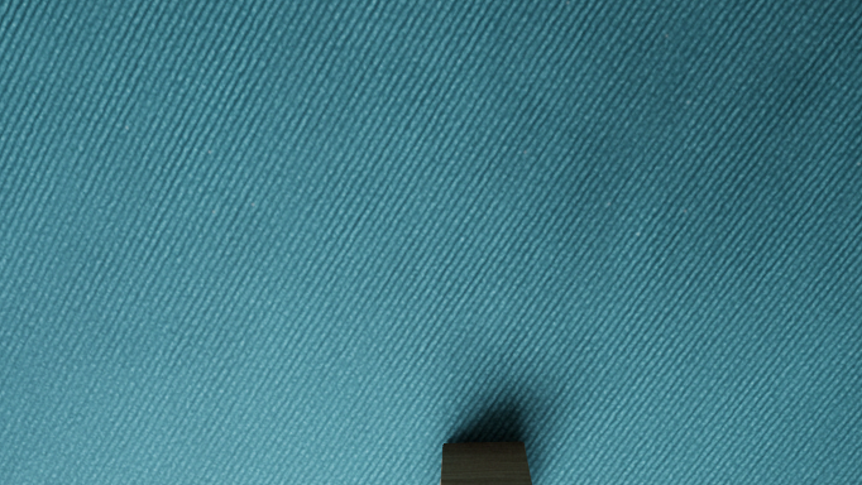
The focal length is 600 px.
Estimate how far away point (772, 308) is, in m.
0.195
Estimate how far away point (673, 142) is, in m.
0.185
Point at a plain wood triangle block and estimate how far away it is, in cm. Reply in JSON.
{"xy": [464, 480], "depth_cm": 18.3}
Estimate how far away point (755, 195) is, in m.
0.188
